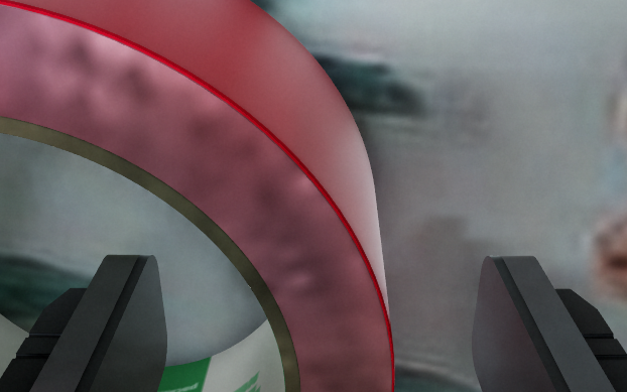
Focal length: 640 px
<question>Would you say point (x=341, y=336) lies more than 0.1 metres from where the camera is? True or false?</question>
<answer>false</answer>
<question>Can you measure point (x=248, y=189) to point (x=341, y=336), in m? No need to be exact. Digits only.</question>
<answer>0.02</answer>
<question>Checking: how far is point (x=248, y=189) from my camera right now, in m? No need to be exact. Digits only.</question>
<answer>0.07</answer>
